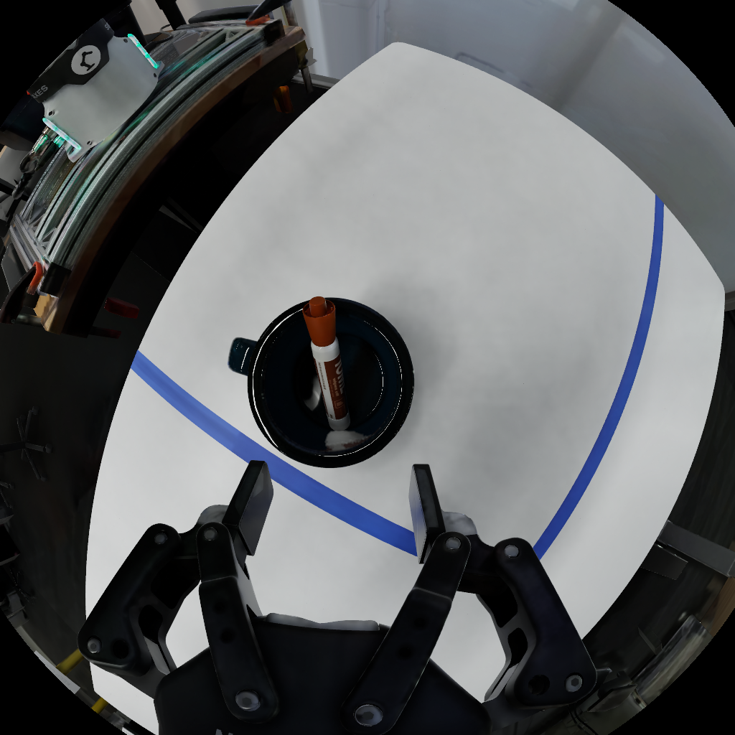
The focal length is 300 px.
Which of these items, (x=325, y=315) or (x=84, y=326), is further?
(x=84, y=326)

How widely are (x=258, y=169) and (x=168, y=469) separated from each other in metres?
0.351

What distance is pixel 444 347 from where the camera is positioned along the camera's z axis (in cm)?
27.1

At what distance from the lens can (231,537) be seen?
0.277ft

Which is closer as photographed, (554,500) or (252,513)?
(252,513)

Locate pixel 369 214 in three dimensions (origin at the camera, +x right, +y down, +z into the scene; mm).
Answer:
(2, -153, 276)

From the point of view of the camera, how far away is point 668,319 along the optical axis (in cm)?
27.1

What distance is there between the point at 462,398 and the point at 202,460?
0.265 metres

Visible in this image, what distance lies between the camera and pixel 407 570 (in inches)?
10.40

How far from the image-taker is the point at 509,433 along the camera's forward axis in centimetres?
26.8

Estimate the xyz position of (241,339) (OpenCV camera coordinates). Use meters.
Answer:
(-0.085, -0.019, 0.191)

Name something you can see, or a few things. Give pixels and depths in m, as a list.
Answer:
- orange brown marker (337,410): 0.223 m

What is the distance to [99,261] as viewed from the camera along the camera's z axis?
29.6 centimetres

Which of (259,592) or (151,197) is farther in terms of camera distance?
(151,197)

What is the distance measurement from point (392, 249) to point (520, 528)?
1.047ft

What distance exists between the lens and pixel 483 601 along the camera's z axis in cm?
7.7

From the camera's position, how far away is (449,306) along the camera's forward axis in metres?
0.272

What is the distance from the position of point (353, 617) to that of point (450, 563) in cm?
29.8
